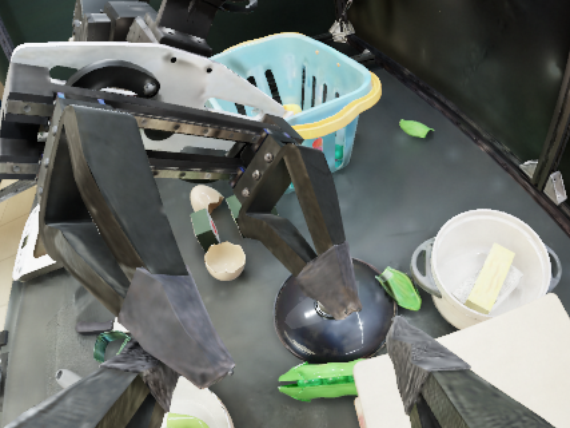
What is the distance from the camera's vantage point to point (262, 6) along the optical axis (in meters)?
0.671

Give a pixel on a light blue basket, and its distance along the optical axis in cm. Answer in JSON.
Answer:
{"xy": [279, 54], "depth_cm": 51.8}

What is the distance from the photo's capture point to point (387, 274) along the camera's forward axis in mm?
335

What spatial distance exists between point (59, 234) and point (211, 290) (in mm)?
293

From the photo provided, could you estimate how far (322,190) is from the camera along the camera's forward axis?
5.98 inches

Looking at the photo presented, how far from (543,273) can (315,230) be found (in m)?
0.249

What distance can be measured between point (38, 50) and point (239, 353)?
0.301 m

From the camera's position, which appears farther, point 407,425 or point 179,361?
point 407,425

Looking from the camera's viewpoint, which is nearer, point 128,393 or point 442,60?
point 128,393

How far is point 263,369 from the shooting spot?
30.6 cm

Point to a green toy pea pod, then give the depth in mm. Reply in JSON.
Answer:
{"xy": [330, 372], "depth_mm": 271}

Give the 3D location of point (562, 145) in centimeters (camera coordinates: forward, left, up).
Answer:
(30.2, -31.0, 7.2)

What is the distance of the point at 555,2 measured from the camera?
0.774 ft

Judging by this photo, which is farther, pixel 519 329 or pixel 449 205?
pixel 449 205

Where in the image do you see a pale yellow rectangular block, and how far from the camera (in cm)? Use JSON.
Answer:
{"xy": [494, 269], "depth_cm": 28.3}

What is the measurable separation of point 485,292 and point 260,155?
234 mm

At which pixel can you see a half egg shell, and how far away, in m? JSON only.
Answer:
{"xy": [220, 262], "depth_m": 0.388}

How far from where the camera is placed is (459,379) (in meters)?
0.070

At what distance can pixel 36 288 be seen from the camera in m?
0.417

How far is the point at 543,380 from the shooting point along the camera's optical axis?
0.154 m

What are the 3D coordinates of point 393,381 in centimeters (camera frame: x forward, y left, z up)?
(18.0, -6.1, -9.7)
